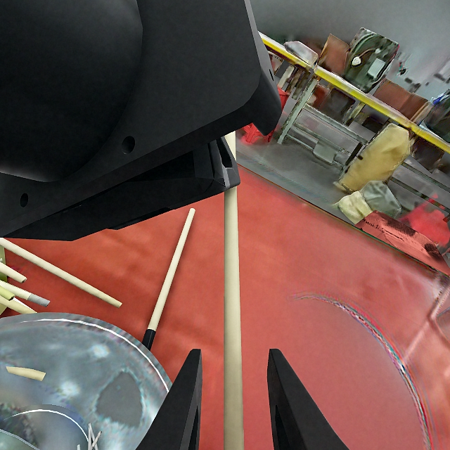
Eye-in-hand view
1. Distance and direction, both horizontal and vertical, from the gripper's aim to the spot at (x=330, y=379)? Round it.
Right by 11 centimeters, down by 19 centimeters
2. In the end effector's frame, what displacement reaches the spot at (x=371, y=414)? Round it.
Right by 14 centimeters, down by 21 centimeters, forward by 10 centimeters
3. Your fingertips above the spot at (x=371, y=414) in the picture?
Yes
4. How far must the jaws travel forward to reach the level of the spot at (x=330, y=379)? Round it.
12 centimeters
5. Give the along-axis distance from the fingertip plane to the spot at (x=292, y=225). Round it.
36 centimeters
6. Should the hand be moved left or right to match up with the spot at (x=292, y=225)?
Right
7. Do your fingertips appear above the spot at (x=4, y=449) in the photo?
Yes
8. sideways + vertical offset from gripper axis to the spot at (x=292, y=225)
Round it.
Right by 12 centimeters, down by 13 centimeters
